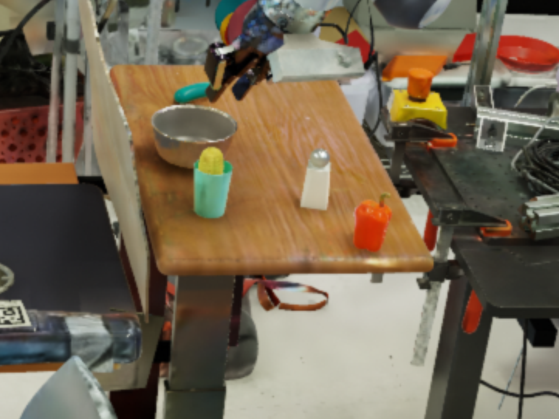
1. How far does the cardboard panel @ column 116, row 172 lie from the point of view of this shot, in meters? Answer in a sentence.
By my estimate, the cardboard panel @ column 116, row 172 is 2.27 meters from the camera.
2. Which is more close to camera, the spot at pixel column 316, row 14 or the silver metal bowl @ column 200, row 122? Answer in a sentence.
From the camera's viewpoint, the closer of the spot at pixel column 316, row 14 and the silver metal bowl @ column 200, row 122 is the spot at pixel column 316, row 14.
3. How far away does the clamp @ column 468, row 214 sit from the point where this was shot, in meters? Answer in a sentence.
Relative to the camera, the clamp @ column 468, row 214 sits at a depth of 2.23 meters.
4. Now find how far the spot at pixel column 19, row 241 is from the clamp @ column 468, row 214. Use meters. Answer in a sentence.
In the real scene, the clamp @ column 468, row 214 and the spot at pixel column 19, row 241 are separated by 0.61 meters, point to point.
5. Would you say the black rectangular board @ column 8, row 305 sits under 4 meters away from the camera? Reply YES or NO.
YES
